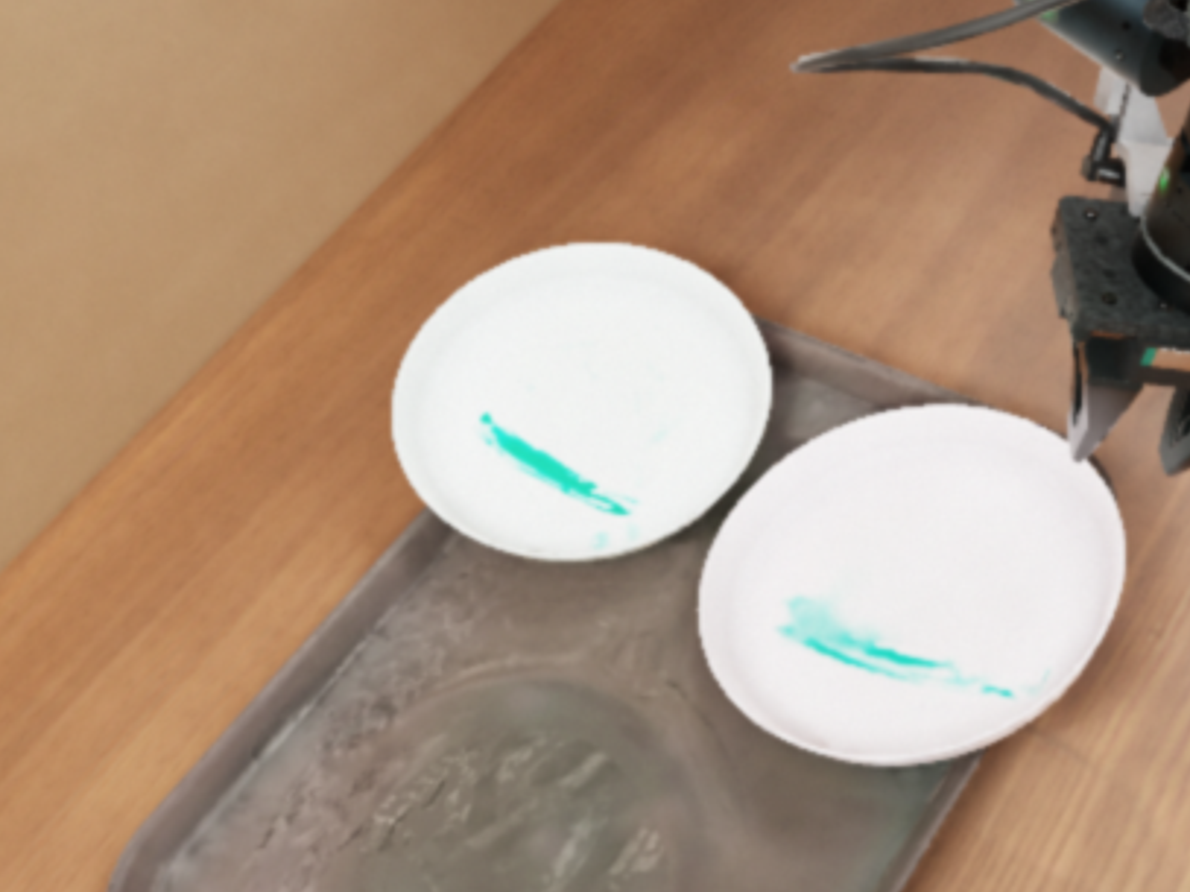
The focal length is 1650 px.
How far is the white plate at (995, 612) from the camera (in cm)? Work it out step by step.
True span ≈ 18.2 cm
Edges: (701, 586), (1122, 586)
Apparent span = 1122 - 701 = 421 px
Distance from the camera = focal length · true span / apparent span = 1650 · 18.2 / 421 = 71.3 cm
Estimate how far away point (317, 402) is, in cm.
88.3
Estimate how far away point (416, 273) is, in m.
0.937
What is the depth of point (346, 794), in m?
0.715
